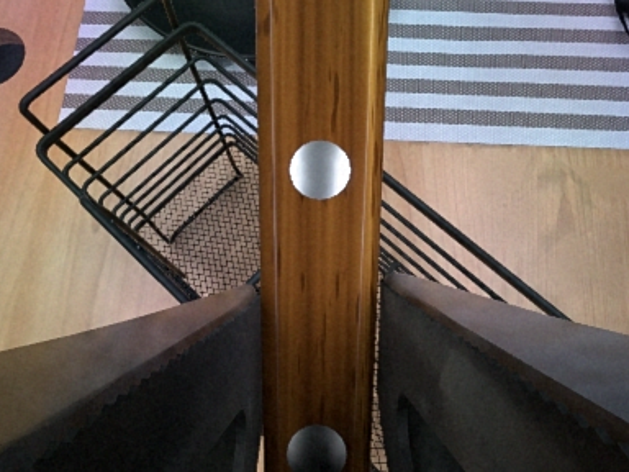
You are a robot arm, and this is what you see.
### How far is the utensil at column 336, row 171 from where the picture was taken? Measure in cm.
5.8 cm

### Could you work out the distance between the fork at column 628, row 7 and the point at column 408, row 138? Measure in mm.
188 mm

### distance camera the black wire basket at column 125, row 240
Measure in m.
0.147 m

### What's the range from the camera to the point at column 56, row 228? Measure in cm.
30.7 cm

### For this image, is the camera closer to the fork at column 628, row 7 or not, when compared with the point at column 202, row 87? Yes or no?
no

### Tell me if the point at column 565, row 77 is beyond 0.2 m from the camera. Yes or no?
yes

